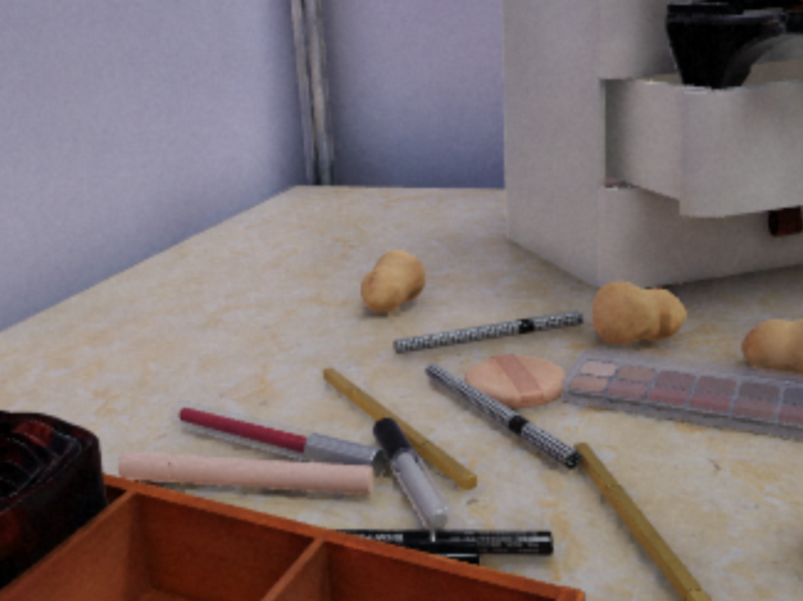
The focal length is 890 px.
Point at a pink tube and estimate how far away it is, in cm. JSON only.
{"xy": [364, 473], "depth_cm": 42.0}
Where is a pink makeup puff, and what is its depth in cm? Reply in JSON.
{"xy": [525, 379], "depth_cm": 50.5}
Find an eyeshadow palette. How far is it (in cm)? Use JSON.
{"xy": [742, 392], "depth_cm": 46.3}
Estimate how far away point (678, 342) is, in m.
0.562
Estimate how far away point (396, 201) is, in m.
0.992
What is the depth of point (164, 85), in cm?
87.8
